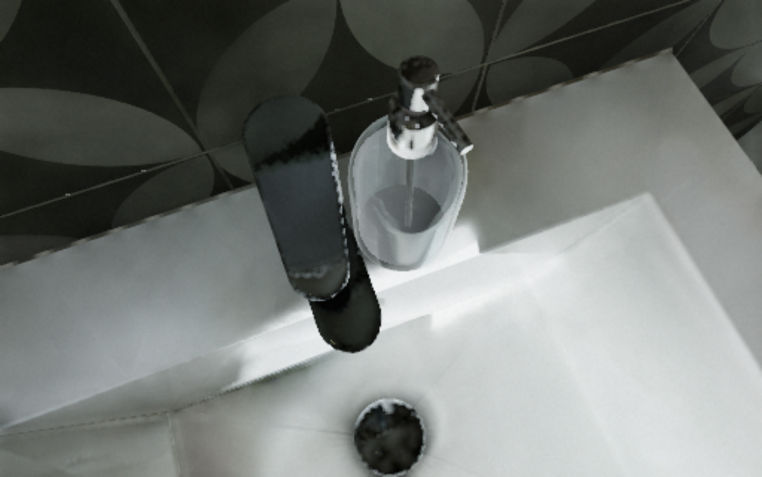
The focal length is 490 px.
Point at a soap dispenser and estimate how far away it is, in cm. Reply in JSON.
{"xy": [390, 196], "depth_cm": 28.4}
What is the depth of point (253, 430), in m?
0.47
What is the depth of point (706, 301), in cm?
39.0
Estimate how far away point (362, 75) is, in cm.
34.2
